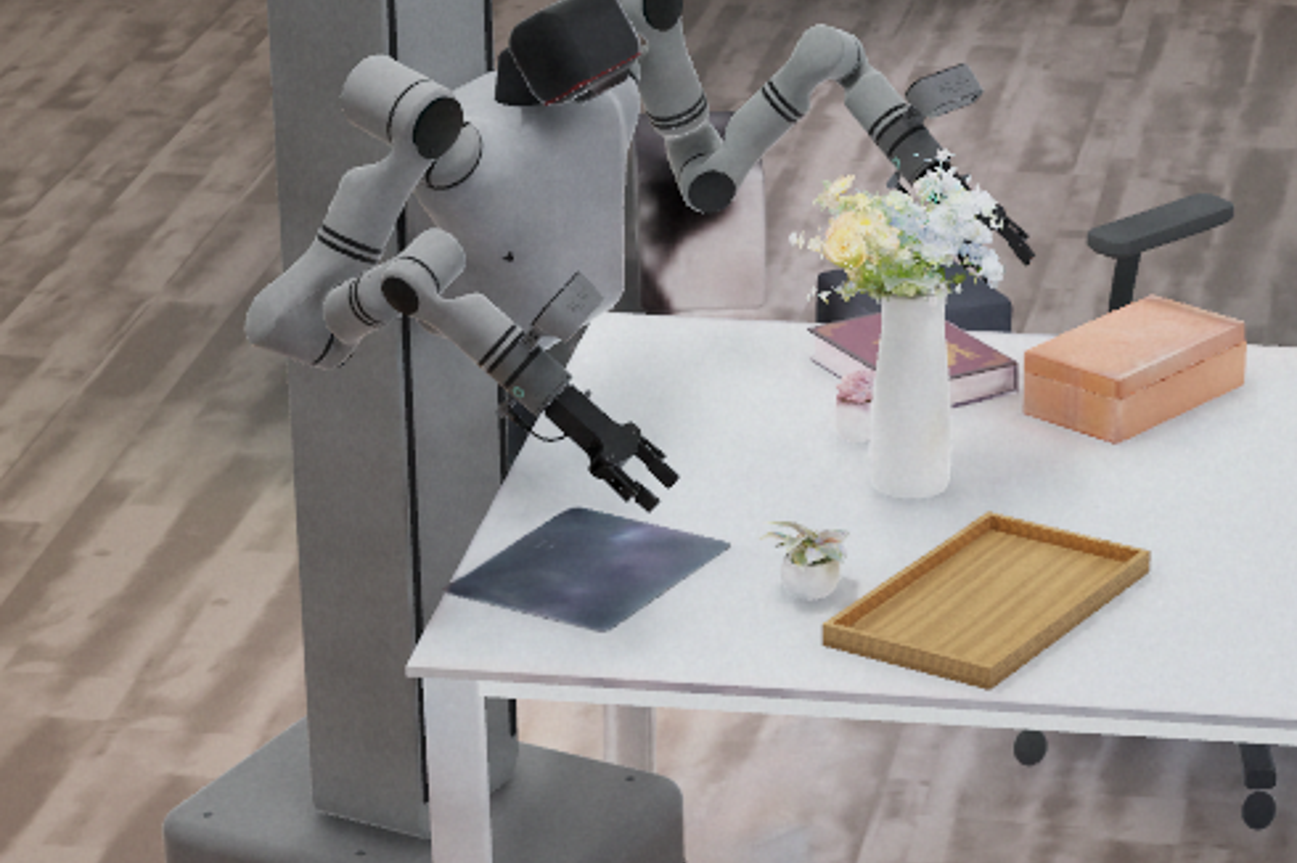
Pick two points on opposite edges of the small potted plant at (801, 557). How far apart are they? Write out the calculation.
Real span: about 7.3 cm
Opposite edges: (795, 595), (806, 527)
Apparent span = sqrt((806 - 795)^2 + (595 - 527)^2) = 69 px
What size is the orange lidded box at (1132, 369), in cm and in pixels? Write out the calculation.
Real span: about 28.4 cm
Opposite edges: (1030, 415), (1243, 320)
Apparent span = sqrt((1243 - 1030)^2 + (415 - 320)^2) = 233 px
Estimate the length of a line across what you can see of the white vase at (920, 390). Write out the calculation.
Real span: about 8.5 cm
Opposite edges: (873, 390), (950, 390)
Apparent span = 950 - 873 = 77 px
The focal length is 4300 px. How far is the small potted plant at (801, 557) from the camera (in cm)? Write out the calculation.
Depth = focal length * real span / apparent span = 4300 * 7.3 / 69 = 454.9 cm
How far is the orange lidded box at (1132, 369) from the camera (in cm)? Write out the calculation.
Depth = focal length * real span / apparent span = 4300 * 28.4 / 233 = 524.1 cm
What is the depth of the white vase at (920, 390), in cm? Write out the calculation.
Depth = focal length * real span / apparent span = 4300 * 8.5 / 77 = 474.7 cm
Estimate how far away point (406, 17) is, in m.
4.667
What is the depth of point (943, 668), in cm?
435.2
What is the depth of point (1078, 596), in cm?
447.7
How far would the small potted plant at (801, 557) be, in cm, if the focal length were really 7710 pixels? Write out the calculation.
Depth = focal length * real span / apparent span = 7710 * 7.3 / 69 = 815.7 cm
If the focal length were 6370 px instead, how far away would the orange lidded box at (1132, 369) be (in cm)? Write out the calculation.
Depth = focal length * real span / apparent span = 6370 * 28.4 / 233 = 776.4 cm
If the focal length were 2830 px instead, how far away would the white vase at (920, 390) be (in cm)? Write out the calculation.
Depth = focal length * real span / apparent span = 2830 * 8.5 / 77 = 312.4 cm
